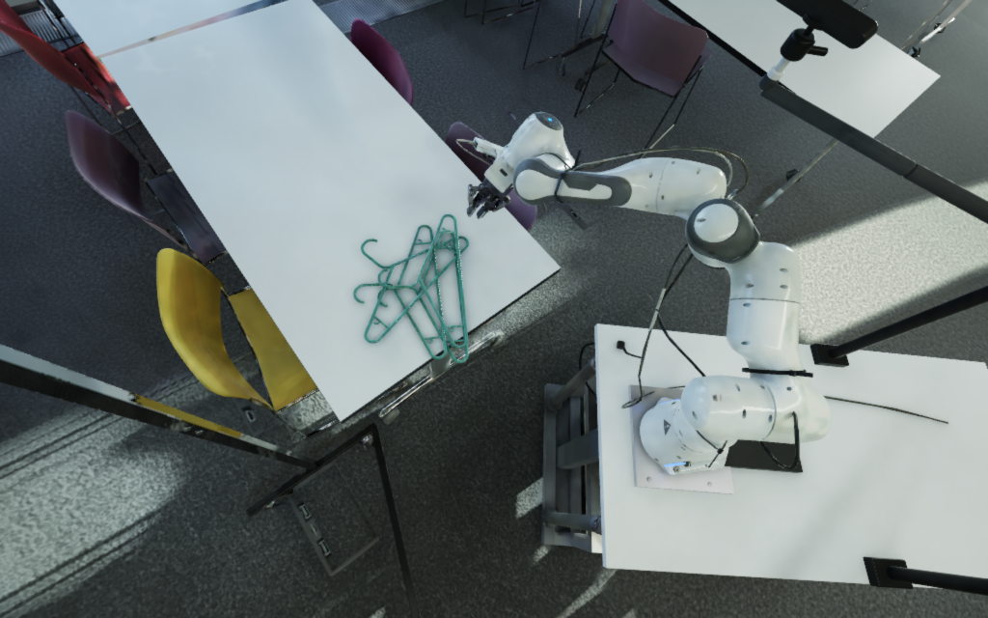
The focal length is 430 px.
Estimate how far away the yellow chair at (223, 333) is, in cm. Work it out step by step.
Actual span ≈ 59.6 cm
Edges: (166, 248), (282, 422)
Span in the image = √((282 − 166)² + (422 − 248)²) = 209 px
Distance from the camera = focal length × actual span / span in the image = 430 × 59.6 / 209 = 122.6 cm
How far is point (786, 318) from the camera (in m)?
0.730
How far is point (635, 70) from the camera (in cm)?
227.3
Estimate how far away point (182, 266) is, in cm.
121.6
